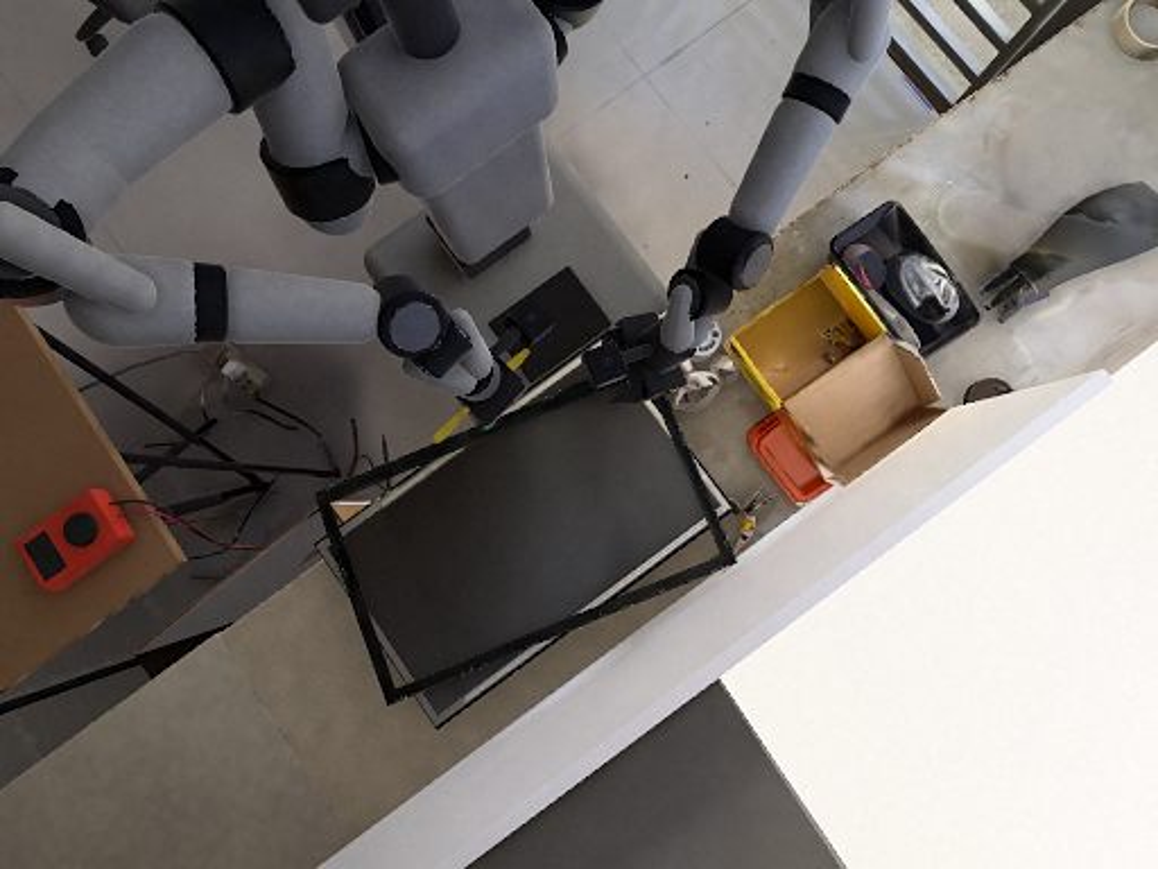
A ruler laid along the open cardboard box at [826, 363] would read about two hundred fifty-eight millimetres.
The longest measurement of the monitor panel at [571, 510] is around four hundred fifty-six millimetres.
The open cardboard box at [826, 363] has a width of one hundred seventy-eight millimetres.
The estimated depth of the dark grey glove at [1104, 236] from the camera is nine hundred forty-five millimetres.
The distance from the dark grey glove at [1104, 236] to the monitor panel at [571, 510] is eight hundred thirty-one millimetres.
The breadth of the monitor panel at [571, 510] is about two hundred fifty-eight millimetres.
